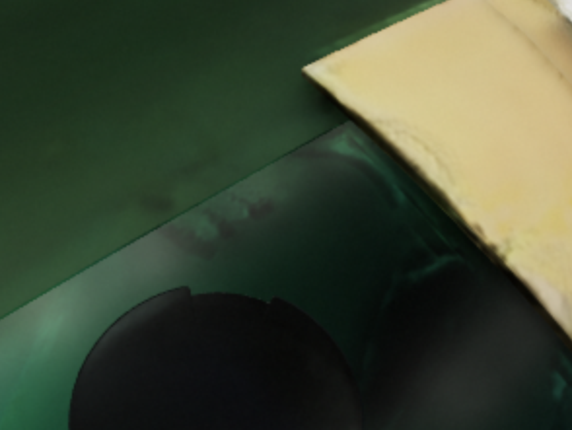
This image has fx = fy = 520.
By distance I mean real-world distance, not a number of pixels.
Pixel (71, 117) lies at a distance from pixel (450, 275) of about 24.9 cm.
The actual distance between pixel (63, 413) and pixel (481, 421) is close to 19.4 cm.
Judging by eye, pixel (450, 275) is 26.2 cm from the camera.
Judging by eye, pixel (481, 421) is 22.4 cm from the camera.
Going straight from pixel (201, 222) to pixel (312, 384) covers 14.7 cm.
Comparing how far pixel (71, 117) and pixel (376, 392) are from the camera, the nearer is pixel (376, 392).
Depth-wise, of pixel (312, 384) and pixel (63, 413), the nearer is pixel (312, 384).
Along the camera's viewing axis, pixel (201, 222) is 26.1 cm out.
